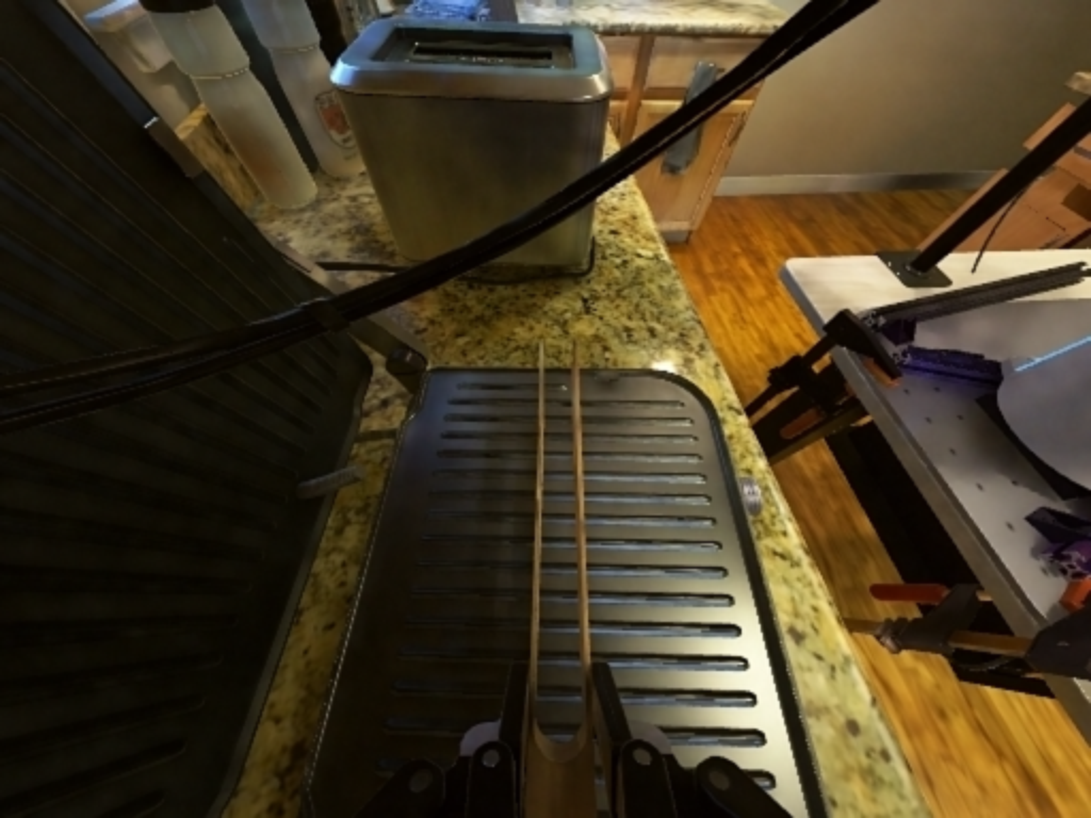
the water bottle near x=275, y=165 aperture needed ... 2.8 inches
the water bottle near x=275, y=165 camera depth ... 18.2 inches
